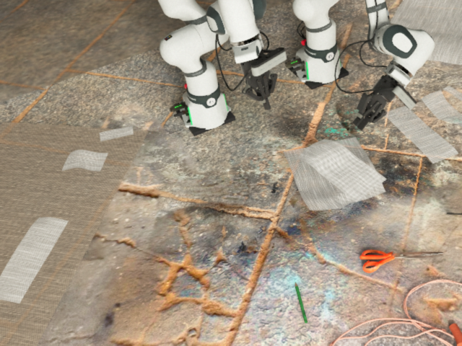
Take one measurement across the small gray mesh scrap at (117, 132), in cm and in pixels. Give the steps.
True size ≈ 12.6 cm
Opposite edges: (99, 137), (132, 130)
Apparent size = √((132 - 99)² + (137 - 130)²) = 34 px
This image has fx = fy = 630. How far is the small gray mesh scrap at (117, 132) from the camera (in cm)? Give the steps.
Distance = focal length · true size / apparent size = 630 · 12.6 / 34 = 233.5 cm
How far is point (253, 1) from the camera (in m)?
1.817
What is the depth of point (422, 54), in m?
1.993
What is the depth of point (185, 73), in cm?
216.9
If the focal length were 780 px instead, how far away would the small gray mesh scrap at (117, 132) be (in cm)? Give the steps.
Distance = focal length · true size / apparent size = 780 · 12.6 / 34 = 289.1 cm
